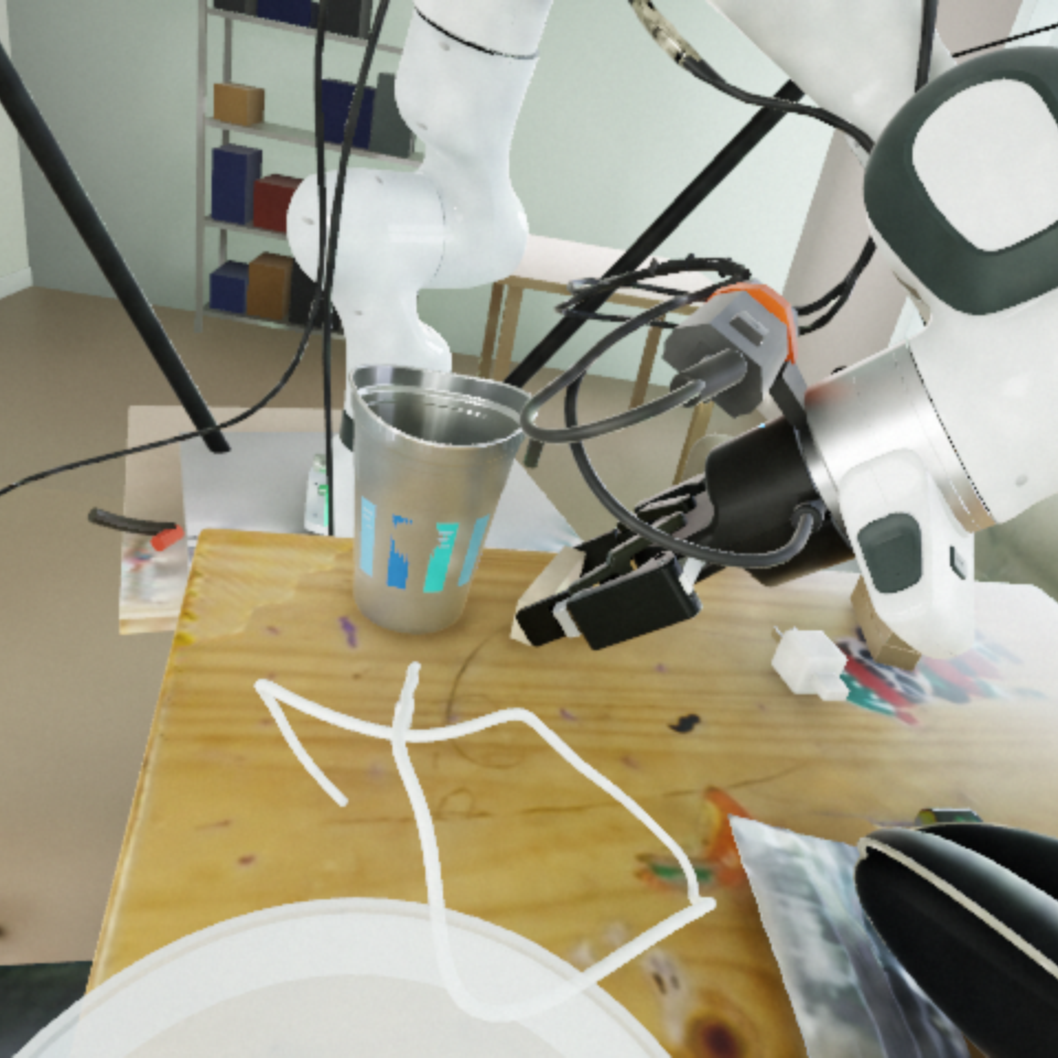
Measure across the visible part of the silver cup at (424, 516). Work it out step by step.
Real span ≈ 14.4 cm
Endpoints: (412, 634), (441, 370)
Span in pixels = sqrt((441 - 412)^2 + (634 - 370)^2) = 266 px
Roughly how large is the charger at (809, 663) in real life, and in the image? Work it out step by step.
Real span ≈ 4.0 cm
Endpoints: (772, 663), (846, 663)
Span in pixels = 846 - 772 = 74 px
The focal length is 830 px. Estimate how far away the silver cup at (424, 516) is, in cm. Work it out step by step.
Distance = focal length * real span / span in pixels = 830 * 14.4 / 266 = 44.9 cm
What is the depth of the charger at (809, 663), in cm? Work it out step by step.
Distance = focal length * real span / span in pixels = 830 * 4.0 / 74 = 44.9 cm
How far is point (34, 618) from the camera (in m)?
1.92
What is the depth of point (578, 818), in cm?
35.4
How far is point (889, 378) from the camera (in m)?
0.34
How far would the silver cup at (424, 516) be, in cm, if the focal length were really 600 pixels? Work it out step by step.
Distance = focal length * real span / span in pixels = 600 * 14.4 / 266 = 32.5 cm
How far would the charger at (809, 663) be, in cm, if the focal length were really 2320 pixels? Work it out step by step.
Distance = focal length * real span / span in pixels = 2320 * 4.0 / 74 = 125.4 cm
